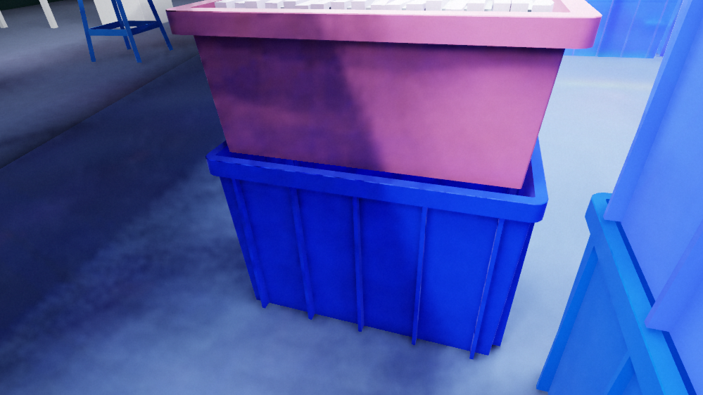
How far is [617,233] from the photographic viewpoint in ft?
1.314

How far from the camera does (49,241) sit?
950mm

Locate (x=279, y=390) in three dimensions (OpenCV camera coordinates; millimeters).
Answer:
(-112, 303, 612)

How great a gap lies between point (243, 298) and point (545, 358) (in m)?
0.554

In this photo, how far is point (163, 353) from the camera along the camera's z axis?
67.5cm

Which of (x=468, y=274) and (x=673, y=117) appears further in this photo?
(x=468, y=274)

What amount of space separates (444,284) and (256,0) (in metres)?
0.465

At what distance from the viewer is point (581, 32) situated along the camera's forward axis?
35.1 cm

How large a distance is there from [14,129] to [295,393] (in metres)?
1.675

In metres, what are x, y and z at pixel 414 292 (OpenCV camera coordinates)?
(0.101, 0.151, 0.618)

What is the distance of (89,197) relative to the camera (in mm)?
1110

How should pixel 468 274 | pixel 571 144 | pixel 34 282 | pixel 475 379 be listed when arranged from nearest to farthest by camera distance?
1. pixel 468 274
2. pixel 475 379
3. pixel 34 282
4. pixel 571 144

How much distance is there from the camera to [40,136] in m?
1.498

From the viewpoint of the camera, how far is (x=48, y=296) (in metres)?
0.797

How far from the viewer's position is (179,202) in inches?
42.31

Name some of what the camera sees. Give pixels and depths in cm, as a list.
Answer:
- pink crate [496,100]: 42.9 cm

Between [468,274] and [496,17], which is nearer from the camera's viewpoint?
[496,17]

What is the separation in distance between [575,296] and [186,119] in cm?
152.3
